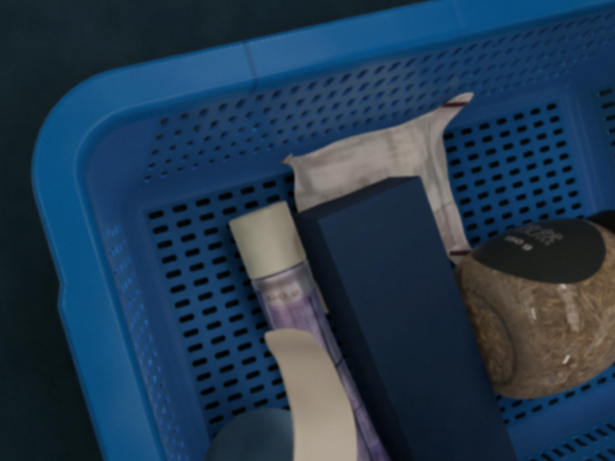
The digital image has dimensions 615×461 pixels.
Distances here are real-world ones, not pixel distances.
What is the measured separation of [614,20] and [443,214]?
0.123 meters

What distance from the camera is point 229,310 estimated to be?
36.8 centimetres

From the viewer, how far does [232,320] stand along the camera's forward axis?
374mm

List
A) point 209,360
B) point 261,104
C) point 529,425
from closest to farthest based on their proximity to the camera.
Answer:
point 261,104, point 209,360, point 529,425

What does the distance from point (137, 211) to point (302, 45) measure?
125 millimetres

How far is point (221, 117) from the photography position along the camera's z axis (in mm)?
295

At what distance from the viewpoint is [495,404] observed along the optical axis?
0.372m

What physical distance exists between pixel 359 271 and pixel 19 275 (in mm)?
156

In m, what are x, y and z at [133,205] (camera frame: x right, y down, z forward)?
(-0.083, -0.012, 0.353)

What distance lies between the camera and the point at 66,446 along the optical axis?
34.4 cm

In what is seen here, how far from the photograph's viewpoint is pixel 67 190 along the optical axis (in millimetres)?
246

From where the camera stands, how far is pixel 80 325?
246 mm

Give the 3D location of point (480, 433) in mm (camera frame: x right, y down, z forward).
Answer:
(86, 100, 370)

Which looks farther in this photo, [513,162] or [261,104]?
[513,162]

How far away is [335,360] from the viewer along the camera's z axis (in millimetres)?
364

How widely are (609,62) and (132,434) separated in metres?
0.325

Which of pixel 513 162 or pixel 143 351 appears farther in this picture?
pixel 513 162

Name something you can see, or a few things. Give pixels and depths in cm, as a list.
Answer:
- dark blue box (451, 401): 36.3 cm
- blue basket (602, 49): 40.7 cm
- glass jar (529, 323): 33.9 cm
